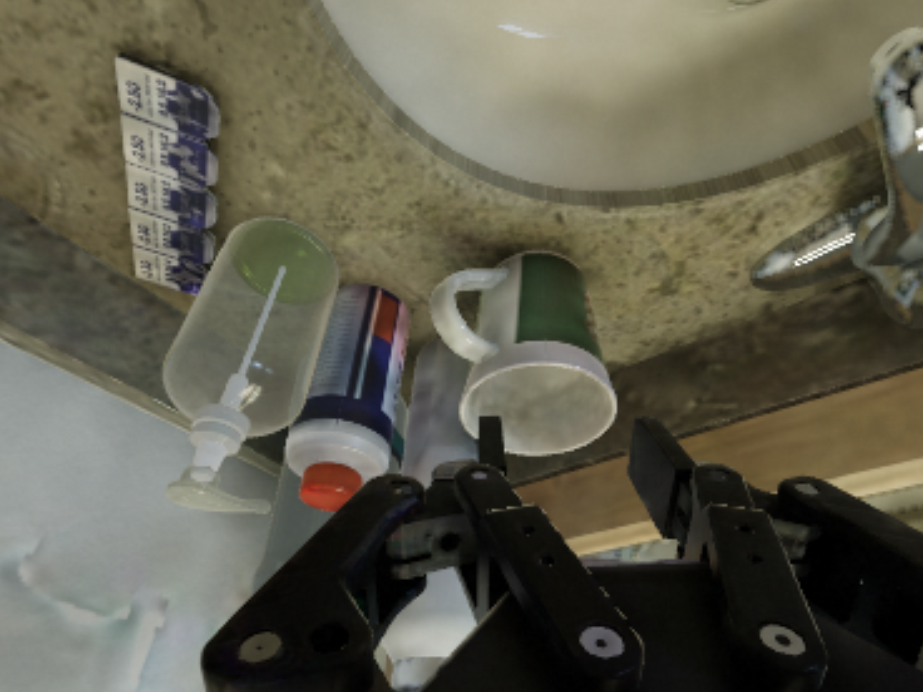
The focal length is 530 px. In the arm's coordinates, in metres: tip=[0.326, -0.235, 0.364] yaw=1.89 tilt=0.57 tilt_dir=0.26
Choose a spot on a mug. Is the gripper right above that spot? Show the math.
Mug: pixel (540, 404)
Spot straight below the gripper: (538, 48)
Offset right in the picture ≈ 0.012 m
Offset up in the picture ≈ -0.144 m
Picture right, in the arm's axes = (cos(yaw), sin(yaw)) = (cos(1.89), sin(1.89)) = (-0.314, 0.949)
Picture up, in the arm's axes = (-sin(yaw), cos(yaw)) = (-0.949, -0.314)
Move = offset right × picture right + offset up × picture up = 0.012 × (-0.314, 0.949) + (-0.144) × (-0.949, -0.314) = (0.133, 0.057) m
New position = tip + move = (0.326, -0.235) + (0.133, 0.057) = (0.459, -0.178) m
Length of the move = √(0.133² + 0.057²) = 0.145 m
Lined up (within 0.02 m)? 0.145 ≥ 0.02, so no
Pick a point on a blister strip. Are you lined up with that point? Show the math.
Blister strip: pixel (171, 229)
Spot straight below the gripper: (538, 48)
Offset right in the picture ≈ -0.223 m
Offset up in the picture ≈ -0.062 m
Picture right, in the arm's axes = (cos(yaw), sin(yaw)) = (cos(1.89), sin(1.89)) = (-0.314, 0.949)
Picture up, in the arm's axes = (-sin(yaw), cos(yaw)) = (-0.949, -0.314)
Move = offset right × picture right + offset up × picture up = -0.223 × (-0.314, 0.949) + (-0.062) × (-0.949, -0.314) = (0.129, -0.192) m
New position = tip + move = (0.326, -0.235) + (0.129, -0.192) = (0.455, -0.427) m
Length of the move = √(0.129² + (-0.192)²) = 0.231 m
Lined up (within 0.02 m)? 0.231 ≥ 0.02, so no
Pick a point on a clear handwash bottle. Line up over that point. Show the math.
Clear handwash bottle: pixel (262, 332)
Spot straight below the gripper: (538, 48)
Offset right in the picture ≈ -0.143 m
Offset up in the picture ≈ -0.061 m
Picture right, in the arm's axes = (cos(yaw), sin(yaw)) = (cos(1.89), sin(1.89)) = (-0.314, 0.949)
Picture up, in the arm's axes = (-sin(yaw), cos(yaw)) = (-0.949, -0.314)
Move = offset right × picture right + offset up × picture up = -0.143 × (-0.314, 0.949) + (-0.061) × (-0.949, -0.314) = (0.103, -0.117) m
New position = tip + move = (0.326, -0.235) + (0.103, -0.117) = (0.429, -0.352) m
Length of the move = √(0.103² + (-0.117)²) = 0.156 m
Lined up to begin with (within 0.02 m)? 0.156 ≥ 0.02, so no
